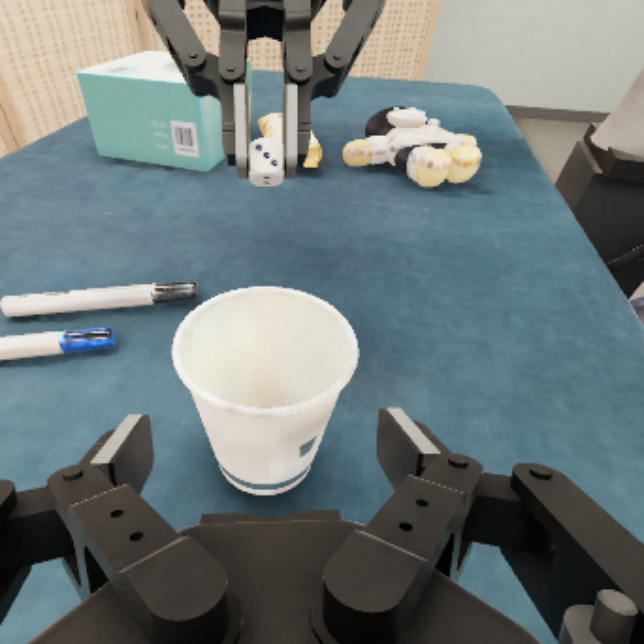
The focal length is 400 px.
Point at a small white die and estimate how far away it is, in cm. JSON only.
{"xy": [272, 168], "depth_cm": 19.9}
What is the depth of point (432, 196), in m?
0.464
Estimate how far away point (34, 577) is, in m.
0.176
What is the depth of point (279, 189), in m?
0.472
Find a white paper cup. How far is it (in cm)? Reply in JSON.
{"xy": [264, 351], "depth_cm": 21.1}
